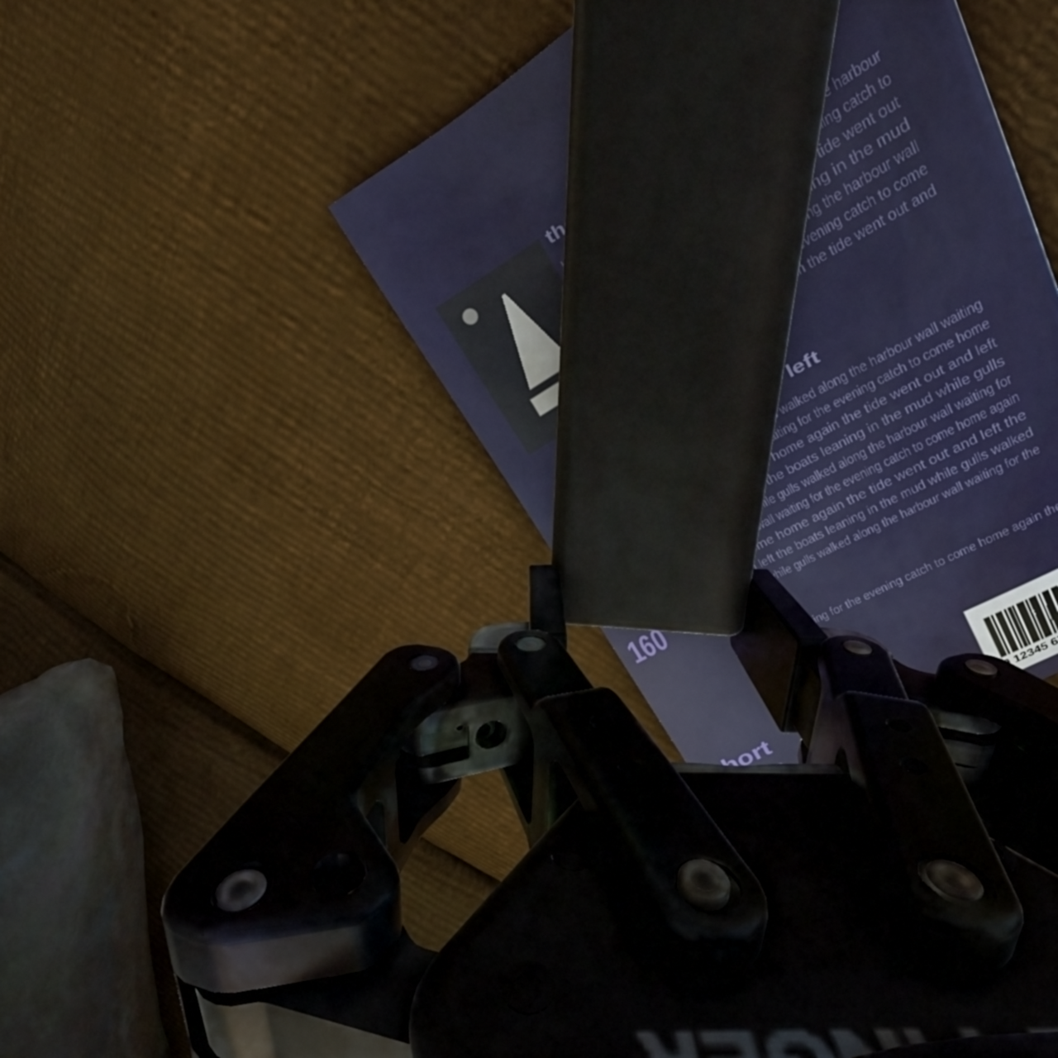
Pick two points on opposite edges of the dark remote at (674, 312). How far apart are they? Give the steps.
Physical size: about 4.6 cm
Endpoints: (561, 308), (791, 318)
Apparent size = sqrt((791 - 561)^2 + (318 - 308)^2) = 230 px
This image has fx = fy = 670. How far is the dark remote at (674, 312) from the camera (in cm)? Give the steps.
Distance = focal length * physical size / apparent size = 670 * 4.6 / 230 = 13.4 cm
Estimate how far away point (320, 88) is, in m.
0.194
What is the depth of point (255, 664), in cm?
26.4
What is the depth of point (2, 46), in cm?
21.9
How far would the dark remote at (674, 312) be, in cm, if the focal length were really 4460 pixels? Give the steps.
Distance = focal length * physical size / apparent size = 4460 * 4.6 / 230 = 89.2 cm
